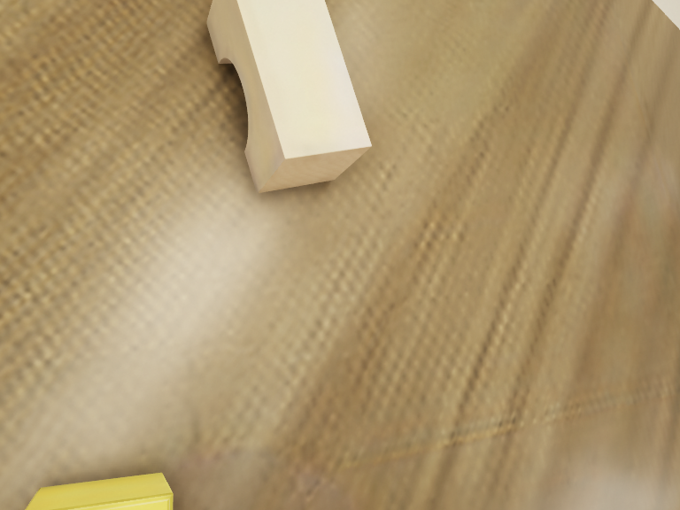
Prompt: How far is the natural wood arch block located at x=297, y=67 from where the picture was taken, in mm?
Response: about 146 mm

Prompt: What's the z-distance of pixel x=199, y=109 from the camera, in mm?
Response: about 161 mm

Prompt: Does pixel x=374, y=220 appear closer to the camera than pixel x=186, y=224 in this picture? Write 1 for yes and 0 for no.
Response: 0

Prompt: Is the distance from the camera to pixel x=560, y=46 greater than the distance to pixel x=435, y=214? Write 1 for yes and 0 for no.
Response: 1

Prompt: What distance separates pixel x=157, y=206 from the camera, in mm?
Response: about 148 mm

Prompt: Estimate the distance that separates the natural wood arch block located at x=297, y=67 and pixel x=199, y=109. Use mm.
Response: about 37 mm

Prompt: the depth at pixel x=128, y=165, in mm?
Response: about 148 mm

Prompt: Give an estimate of the distance between pixel x=157, y=206 and pixel x=374, y=220. Use mm.
Response: about 73 mm

